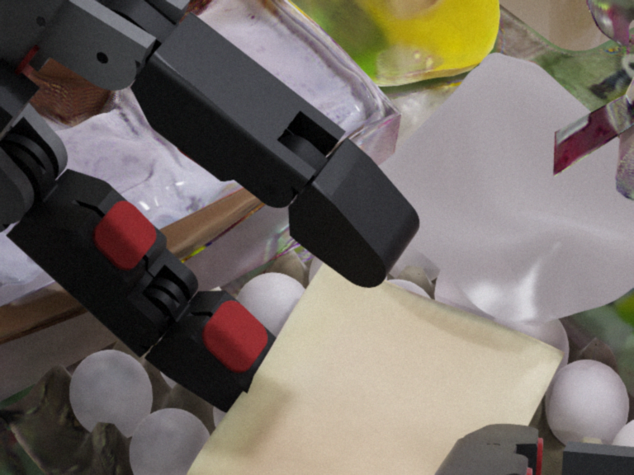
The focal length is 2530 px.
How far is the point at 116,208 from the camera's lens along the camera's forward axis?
47.98 inches

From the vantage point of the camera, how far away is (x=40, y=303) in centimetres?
127.3

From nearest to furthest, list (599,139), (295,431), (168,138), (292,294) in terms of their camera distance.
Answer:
(168,138)
(295,431)
(292,294)
(599,139)

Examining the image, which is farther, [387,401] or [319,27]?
[319,27]

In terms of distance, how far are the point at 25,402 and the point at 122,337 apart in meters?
0.082

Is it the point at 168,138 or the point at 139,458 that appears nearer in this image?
the point at 168,138

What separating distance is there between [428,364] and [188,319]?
4.80 inches

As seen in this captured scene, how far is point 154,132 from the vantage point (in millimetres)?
1372

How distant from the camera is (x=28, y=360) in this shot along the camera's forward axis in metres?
1.309

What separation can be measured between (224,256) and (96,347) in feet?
0.283

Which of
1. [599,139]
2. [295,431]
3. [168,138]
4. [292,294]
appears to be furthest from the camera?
[599,139]

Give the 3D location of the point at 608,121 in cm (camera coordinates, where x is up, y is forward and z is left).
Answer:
(6.3, 138.4, -16.0)

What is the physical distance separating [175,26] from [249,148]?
0.216 feet

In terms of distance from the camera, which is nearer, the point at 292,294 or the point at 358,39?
the point at 292,294

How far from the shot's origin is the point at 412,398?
48.70 inches

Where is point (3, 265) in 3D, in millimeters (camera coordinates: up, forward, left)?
(-14, 1287, 159)

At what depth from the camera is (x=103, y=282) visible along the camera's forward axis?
121.2 centimetres

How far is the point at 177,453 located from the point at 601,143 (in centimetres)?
31.6

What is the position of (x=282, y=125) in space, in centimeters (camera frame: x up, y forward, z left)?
(5.0, 112.4, 1.5)

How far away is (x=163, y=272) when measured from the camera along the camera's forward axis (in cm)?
123.8

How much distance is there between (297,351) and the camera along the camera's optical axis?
4.059ft

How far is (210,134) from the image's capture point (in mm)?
1121

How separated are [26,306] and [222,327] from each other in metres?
0.113
